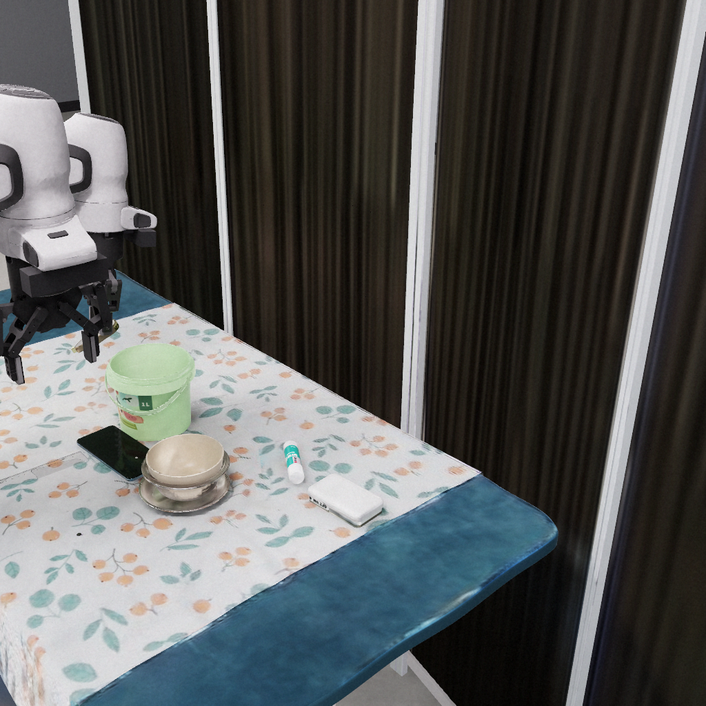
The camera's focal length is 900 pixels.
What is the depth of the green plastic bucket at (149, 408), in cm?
162.6
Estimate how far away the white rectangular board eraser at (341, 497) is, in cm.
140.9
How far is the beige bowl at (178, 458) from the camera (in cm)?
136.2
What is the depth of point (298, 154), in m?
1.671
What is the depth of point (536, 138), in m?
1.286
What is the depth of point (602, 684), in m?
1.408
